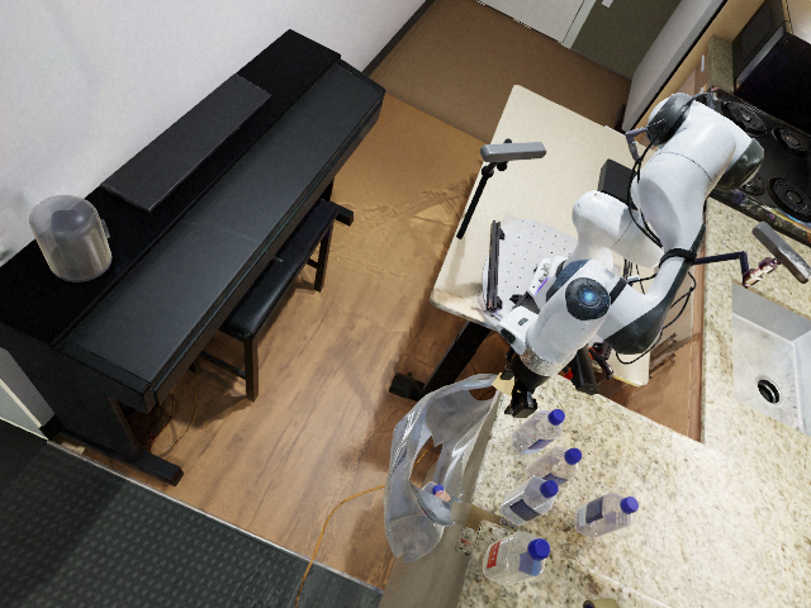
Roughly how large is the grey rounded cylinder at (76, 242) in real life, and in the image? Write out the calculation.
Real size ≈ 19.4 cm
Edge pixels: (54, 196), (93, 278)
Size in pixels = √((93 − 54)² + (278 − 196)²) = 91 px
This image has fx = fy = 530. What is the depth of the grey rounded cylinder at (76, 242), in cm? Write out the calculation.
Distance from the camera = focal length × real size ÷ size in pixels = 530 × 19.4 ÷ 91 = 113.0 cm
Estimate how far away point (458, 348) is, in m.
1.78
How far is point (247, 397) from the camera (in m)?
1.96
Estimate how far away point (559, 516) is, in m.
1.18
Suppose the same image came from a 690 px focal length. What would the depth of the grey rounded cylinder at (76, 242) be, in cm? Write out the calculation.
Distance from the camera = focal length × real size ÷ size in pixels = 690 × 19.4 ÷ 91 = 147.1 cm
